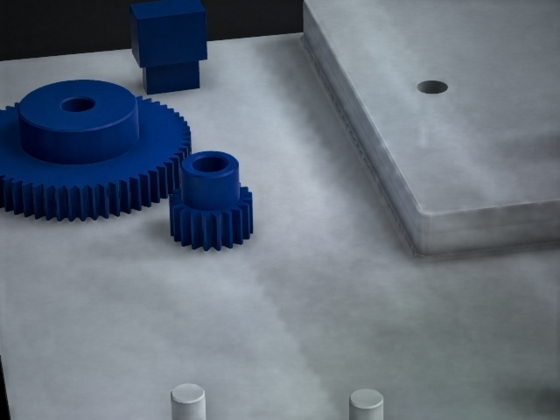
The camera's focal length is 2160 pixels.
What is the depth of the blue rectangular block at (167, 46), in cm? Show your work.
Physical span ~ 2.4 cm
Edge pixels: (131, 48), (207, 45)
Apparent span = sqrt((207 - 131)**2 + (48 - 45)**2) = 76 px
Distance from the camera = focal length * physical span / apparent span = 2160 * 2.4 / 76 = 68.2 cm
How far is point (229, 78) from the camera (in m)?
0.668
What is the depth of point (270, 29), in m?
0.717
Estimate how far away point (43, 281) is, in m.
0.560
